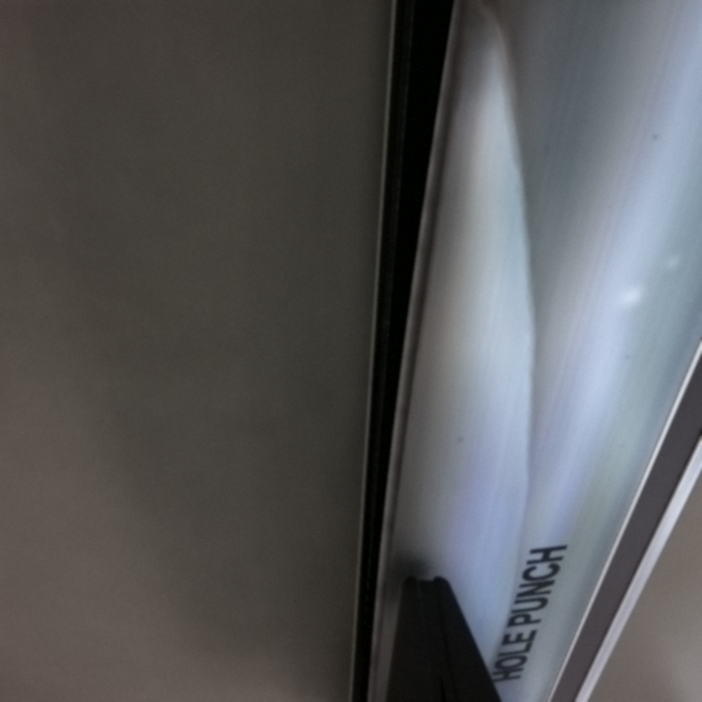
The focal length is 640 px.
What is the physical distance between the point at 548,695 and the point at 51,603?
13.1cm

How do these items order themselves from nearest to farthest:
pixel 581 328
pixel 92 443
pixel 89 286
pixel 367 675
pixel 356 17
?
1. pixel 581 328
2. pixel 356 17
3. pixel 89 286
4. pixel 92 443
5. pixel 367 675

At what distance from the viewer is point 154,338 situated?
122 millimetres

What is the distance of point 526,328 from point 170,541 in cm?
12.1

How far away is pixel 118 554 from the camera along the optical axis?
161 mm

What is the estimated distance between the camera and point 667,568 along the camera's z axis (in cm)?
15.8

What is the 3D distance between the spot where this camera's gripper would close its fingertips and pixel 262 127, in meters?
0.074

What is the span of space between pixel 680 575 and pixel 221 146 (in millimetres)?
147

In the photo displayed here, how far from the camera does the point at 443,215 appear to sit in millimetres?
57

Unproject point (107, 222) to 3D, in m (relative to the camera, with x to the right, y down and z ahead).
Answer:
(-0.041, -0.022, 0.109)

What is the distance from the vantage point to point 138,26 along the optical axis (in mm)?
91

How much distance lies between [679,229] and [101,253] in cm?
9.1

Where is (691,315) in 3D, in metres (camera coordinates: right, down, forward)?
(0.036, -0.004, 0.068)

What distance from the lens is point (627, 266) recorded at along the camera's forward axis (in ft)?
0.204

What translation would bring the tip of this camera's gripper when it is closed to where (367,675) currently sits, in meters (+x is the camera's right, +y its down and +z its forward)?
(-0.006, 0.048, 0.077)

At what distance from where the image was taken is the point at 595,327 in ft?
0.216

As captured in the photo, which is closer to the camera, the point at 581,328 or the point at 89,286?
the point at 581,328

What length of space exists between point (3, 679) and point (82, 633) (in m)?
0.041

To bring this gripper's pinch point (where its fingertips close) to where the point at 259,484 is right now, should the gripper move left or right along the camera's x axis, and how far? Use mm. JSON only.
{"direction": "left", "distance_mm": 31}

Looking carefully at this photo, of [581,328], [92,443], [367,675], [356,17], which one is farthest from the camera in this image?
[367,675]

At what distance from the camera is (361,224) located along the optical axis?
0.108m

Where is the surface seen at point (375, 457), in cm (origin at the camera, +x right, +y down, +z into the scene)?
(0.4, 2.0, 11.8)

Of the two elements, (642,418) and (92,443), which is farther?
(92,443)

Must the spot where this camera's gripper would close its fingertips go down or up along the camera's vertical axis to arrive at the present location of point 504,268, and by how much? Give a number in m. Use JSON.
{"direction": "up", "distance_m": 0.042}

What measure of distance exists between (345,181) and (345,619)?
0.404 ft

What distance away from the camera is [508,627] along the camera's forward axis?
0.098m

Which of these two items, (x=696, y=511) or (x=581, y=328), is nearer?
(x=581, y=328)
